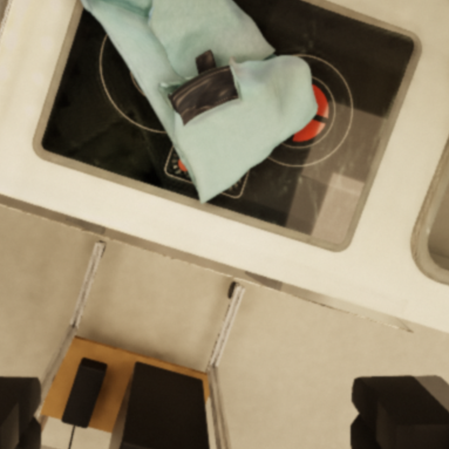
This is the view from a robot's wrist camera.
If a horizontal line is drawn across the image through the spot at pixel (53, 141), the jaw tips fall below it.
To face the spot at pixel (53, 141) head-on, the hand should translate 110 millimeters left and 53 millimeters up.
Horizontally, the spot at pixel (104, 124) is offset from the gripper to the left.
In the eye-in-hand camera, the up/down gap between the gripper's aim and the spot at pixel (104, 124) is 66 millimeters up.
